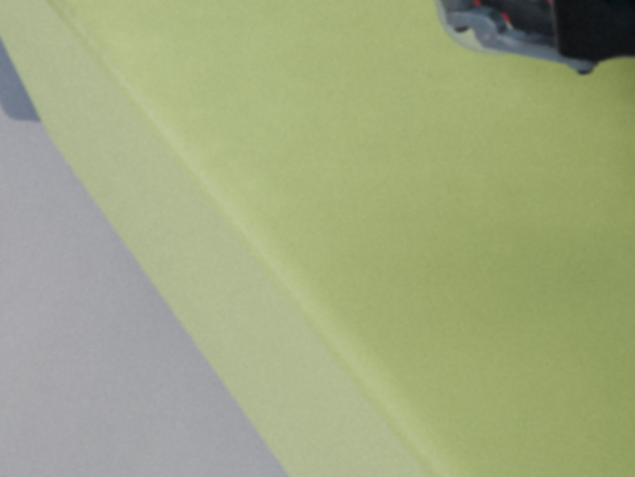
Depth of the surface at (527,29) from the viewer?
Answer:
16.7 inches
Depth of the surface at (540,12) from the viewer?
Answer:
16.4 inches
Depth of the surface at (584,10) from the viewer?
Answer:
15.1 inches
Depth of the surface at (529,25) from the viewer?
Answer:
16.7 inches
